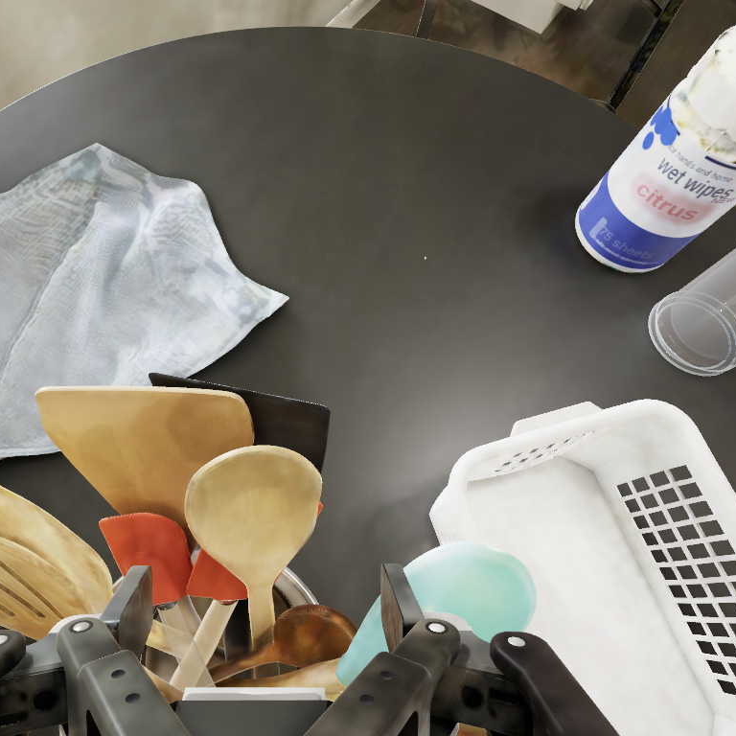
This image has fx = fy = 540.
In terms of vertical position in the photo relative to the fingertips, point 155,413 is further up.
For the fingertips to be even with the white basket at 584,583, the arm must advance 25 centimetres.
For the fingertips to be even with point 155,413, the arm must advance 3 centimetres.
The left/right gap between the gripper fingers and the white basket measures 26 centimetres to the right.
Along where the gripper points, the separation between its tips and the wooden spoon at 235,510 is 4 centimetres.
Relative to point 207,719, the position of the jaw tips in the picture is higher.
